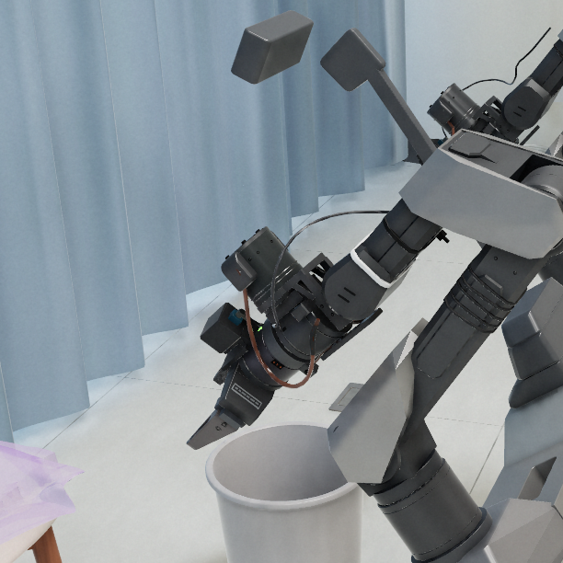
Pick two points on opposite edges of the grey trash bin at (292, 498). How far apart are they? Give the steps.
True span ≈ 19.7 cm
Edges: (224, 545), (362, 513)
Apparent span = √((362 - 224)² + (545 - 513)²) = 142 px
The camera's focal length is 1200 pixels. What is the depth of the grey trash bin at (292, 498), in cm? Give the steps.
Depth = focal length · true span / apparent span = 1200 · 19.7 / 142 = 166.5 cm
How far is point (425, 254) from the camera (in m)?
3.076
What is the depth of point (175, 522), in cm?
198.2
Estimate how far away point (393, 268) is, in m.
1.035
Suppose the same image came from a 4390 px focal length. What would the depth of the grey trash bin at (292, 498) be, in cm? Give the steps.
Depth = focal length · true span / apparent span = 4390 · 19.7 / 142 = 609.0 cm
